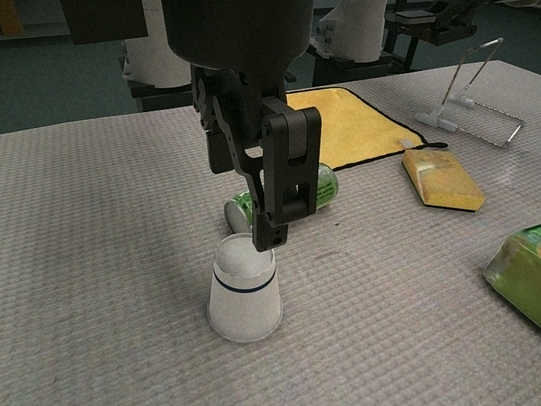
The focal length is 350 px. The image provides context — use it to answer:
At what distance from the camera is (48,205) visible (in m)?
0.438

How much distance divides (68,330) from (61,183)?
24.1 centimetres

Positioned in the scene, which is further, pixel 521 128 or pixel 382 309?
pixel 521 128

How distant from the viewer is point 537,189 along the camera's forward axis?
524mm

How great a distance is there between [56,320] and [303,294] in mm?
238

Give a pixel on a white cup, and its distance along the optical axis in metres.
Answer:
(239, 270), 0.280 metres

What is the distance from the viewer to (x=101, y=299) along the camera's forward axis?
1.111 ft

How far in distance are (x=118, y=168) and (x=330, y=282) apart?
0.348 metres

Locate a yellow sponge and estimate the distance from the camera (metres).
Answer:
(432, 189), 0.465 metres

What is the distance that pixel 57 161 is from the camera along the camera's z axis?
514 mm

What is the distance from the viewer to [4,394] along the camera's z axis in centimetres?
26.8

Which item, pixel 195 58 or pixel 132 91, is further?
pixel 132 91

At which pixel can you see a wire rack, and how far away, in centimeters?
(432,120), 66.0 centimeters

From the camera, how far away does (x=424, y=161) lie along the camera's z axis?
20.36 inches

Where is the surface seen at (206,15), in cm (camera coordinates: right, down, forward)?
(-2.7, -7.8, 14.5)

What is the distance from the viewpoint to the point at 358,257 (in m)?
0.401

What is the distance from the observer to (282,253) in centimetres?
39.9

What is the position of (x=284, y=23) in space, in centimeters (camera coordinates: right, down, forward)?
(0.6, -7.8, 15.2)

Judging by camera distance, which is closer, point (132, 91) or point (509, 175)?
point (509, 175)

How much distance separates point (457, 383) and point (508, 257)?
0.441 feet
